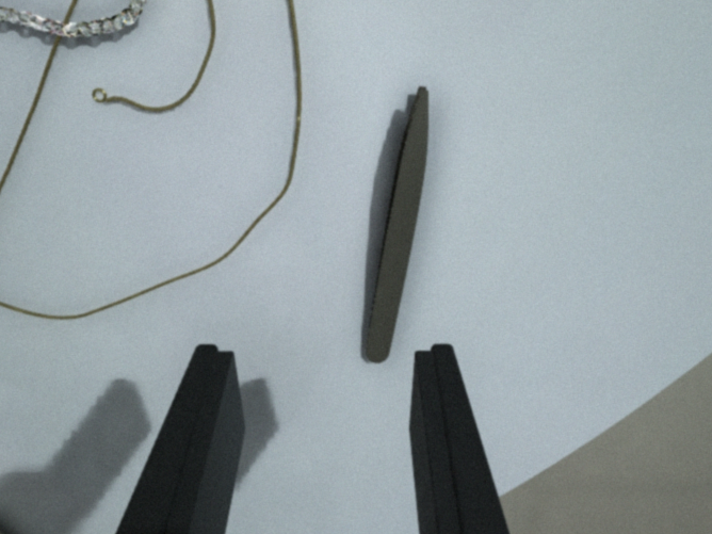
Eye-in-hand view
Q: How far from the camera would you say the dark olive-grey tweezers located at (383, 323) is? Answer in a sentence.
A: The distance between the lens and the dark olive-grey tweezers located at (383, 323) is 18.5cm.
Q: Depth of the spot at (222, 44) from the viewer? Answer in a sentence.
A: Seen from the camera, the spot at (222, 44) lies at a depth of 15.9cm.
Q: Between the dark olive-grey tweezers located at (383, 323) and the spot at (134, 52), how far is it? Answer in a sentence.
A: The actual distance between the spot at (134, 52) and the dark olive-grey tweezers located at (383, 323) is close to 10.5cm.
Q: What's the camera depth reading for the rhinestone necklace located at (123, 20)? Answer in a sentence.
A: Looking through the camera, the rhinestone necklace located at (123, 20) is about 15.2cm away.
